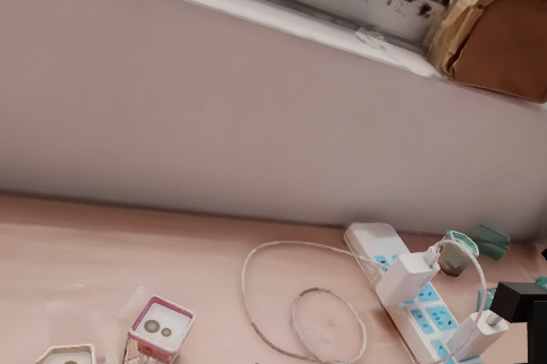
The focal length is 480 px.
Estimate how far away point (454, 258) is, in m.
0.65
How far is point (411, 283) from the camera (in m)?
0.52
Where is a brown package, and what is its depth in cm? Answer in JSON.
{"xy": [486, 52], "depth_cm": 56.8}
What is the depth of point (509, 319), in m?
0.36
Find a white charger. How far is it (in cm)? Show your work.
Position in the image: (391, 285)
Edge pixels: (382, 305), (432, 246)
Apparent size = √((432 - 382)² + (305 - 246)²) = 77 px
Physical size ≈ 8.5 cm
Depth = focal length × physical size / apparent size = 480 × 8.5 / 77 = 53.0 cm
